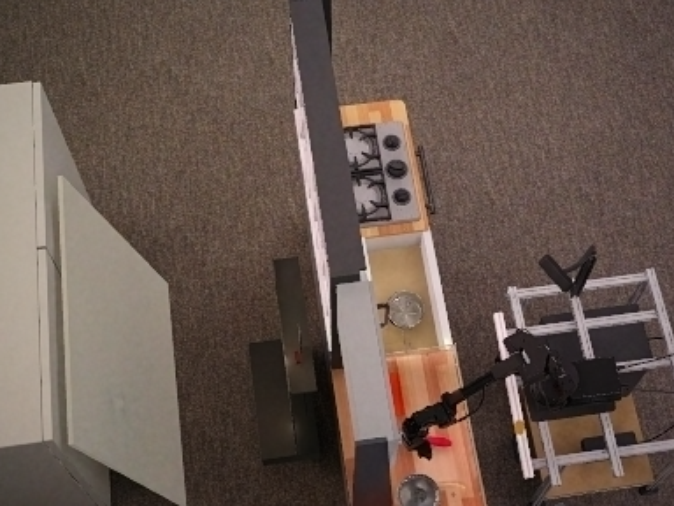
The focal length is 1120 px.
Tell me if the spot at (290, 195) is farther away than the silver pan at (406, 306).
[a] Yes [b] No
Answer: [a]
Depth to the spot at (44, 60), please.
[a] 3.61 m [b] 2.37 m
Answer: [a]
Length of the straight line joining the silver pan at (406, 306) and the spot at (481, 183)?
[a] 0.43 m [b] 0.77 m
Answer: [b]
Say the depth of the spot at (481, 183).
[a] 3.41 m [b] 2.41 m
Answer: [a]
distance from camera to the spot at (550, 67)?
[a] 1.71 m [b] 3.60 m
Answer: [b]
